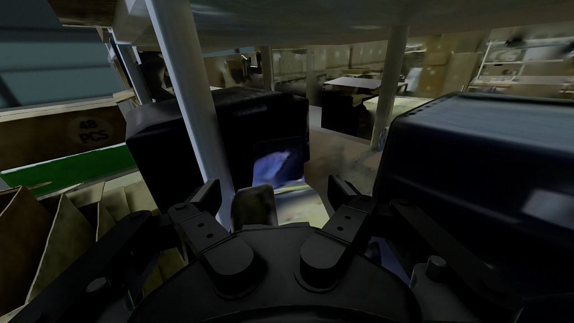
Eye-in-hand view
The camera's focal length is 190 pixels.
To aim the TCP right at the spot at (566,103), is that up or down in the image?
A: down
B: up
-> B: up
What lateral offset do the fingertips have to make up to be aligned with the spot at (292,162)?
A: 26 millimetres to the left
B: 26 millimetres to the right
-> B: 26 millimetres to the right
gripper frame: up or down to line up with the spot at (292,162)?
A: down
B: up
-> A: down
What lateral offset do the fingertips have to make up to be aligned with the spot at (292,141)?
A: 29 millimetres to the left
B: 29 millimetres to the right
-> B: 29 millimetres to the right
